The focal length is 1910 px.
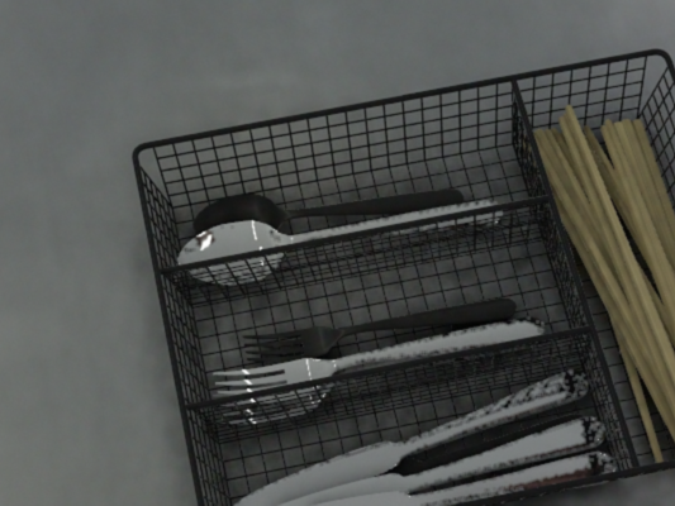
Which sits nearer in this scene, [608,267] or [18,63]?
[608,267]

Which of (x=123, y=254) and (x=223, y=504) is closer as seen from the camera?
(x=223, y=504)

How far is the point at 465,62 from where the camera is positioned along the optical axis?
1.197 m

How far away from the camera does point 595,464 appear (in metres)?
1.044

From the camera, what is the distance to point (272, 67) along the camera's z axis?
1.196 meters

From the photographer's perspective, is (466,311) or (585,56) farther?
(585,56)

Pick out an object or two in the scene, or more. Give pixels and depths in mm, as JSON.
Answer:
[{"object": "black spoon", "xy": [276, 216], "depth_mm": 1127}, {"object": "silver fork", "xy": [300, 366], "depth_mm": 1076}, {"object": "tan chopstick", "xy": [650, 434], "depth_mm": 1056}, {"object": "silver knife", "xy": [592, 435], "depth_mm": 1052}, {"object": "black wire cutlery basket", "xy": [166, 272], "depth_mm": 1064}]

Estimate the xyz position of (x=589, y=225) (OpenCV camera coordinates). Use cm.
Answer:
(14.6, -1.6, 111.2)

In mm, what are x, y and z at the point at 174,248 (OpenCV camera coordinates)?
(-97, -3, 1131)

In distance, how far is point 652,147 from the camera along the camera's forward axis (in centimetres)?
116.3

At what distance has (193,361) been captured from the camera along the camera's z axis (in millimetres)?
1067

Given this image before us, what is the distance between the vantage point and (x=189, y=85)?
1.189 m

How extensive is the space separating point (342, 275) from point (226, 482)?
0.144m

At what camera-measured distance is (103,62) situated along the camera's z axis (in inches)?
47.18

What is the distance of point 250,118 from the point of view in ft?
3.860

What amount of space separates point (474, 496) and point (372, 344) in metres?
0.116

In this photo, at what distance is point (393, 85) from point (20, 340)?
28.1 cm

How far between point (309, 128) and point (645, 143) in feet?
0.668
